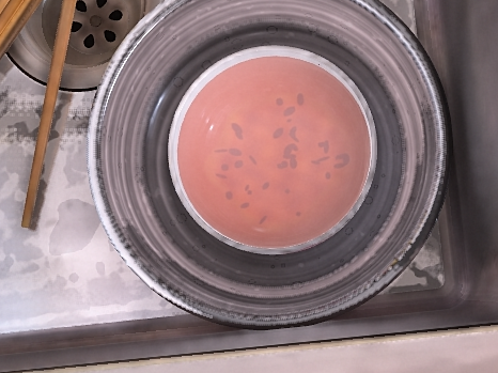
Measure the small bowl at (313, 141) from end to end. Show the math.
Real span ≈ 11.8 cm
Edge pixels: (272, 44), (272, 254)
Span in the image = 254 - 44 = 210 px
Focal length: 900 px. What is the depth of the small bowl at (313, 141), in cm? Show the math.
Depth = focal length · real span / span in the image = 900 · 11.8 / 210 = 50.6 cm
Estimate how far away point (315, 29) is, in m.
0.551
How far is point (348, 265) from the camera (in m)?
0.545
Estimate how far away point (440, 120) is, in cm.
50.2
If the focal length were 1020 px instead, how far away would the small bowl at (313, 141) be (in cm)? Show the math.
Depth = focal length · real span / span in the image = 1020 · 11.8 / 210 = 57.3 cm
